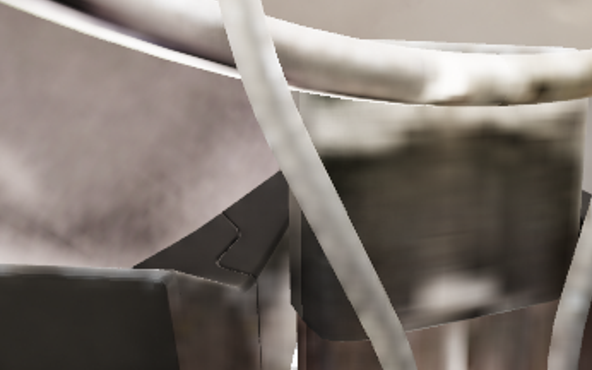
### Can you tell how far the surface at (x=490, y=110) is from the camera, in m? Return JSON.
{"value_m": 0.07}

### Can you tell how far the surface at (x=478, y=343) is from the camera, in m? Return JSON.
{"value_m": 0.07}

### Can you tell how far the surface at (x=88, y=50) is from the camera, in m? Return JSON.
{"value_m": 0.13}

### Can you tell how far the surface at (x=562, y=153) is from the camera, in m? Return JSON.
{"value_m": 0.07}

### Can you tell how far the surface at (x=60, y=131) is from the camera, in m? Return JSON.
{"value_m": 0.13}

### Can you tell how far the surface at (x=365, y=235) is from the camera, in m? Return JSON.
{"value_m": 0.06}

